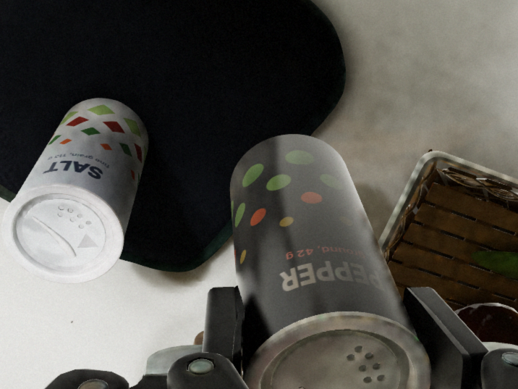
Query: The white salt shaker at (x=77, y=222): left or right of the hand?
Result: left
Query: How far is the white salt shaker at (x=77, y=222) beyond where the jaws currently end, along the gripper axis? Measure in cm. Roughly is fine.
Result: 7 centimeters
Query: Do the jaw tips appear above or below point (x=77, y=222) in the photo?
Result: below
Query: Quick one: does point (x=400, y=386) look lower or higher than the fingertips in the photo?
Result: lower
